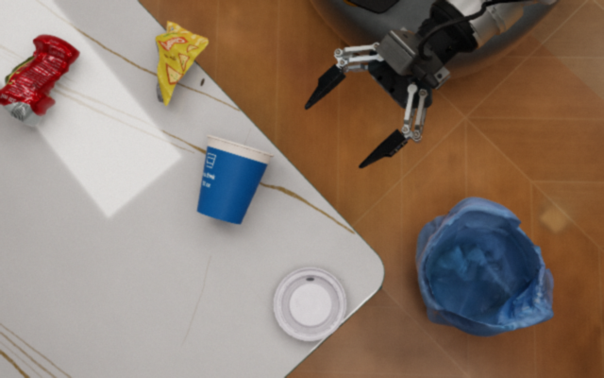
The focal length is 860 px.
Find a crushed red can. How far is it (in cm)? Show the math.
Pixel: (22, 94)
Edges: (16, 119), (56, 37)
Size in the image = sqrt((56 - 16)^2 + (119 - 37)^2) = 91 px
Physical size: about 12.1 cm
Distance from the camera = focal length * physical size / size in the image = 860 * 12.1 / 91 = 114.4 cm
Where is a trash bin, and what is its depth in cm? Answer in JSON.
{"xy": [477, 266], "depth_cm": 182.4}
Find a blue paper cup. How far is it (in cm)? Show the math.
Pixel: (225, 189)
Edges: (217, 219), (240, 144)
Size in the image = sqrt((240 - 217)^2 + (219 - 144)^2) = 78 px
Physical size: about 9.6 cm
Distance from the camera = focal length * physical size / size in the image = 860 * 9.6 / 78 = 105.8 cm
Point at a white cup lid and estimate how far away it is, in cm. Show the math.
Pixel: (309, 298)
Edges: (310, 267), (310, 341)
Size in the image = 341 - 267 = 74 px
Physical size: about 9.1 cm
Distance from the camera = focal length * physical size / size in the image = 860 * 9.1 / 74 = 105.8 cm
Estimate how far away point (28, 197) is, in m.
1.131
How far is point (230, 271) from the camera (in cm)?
109.9
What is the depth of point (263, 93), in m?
1.918
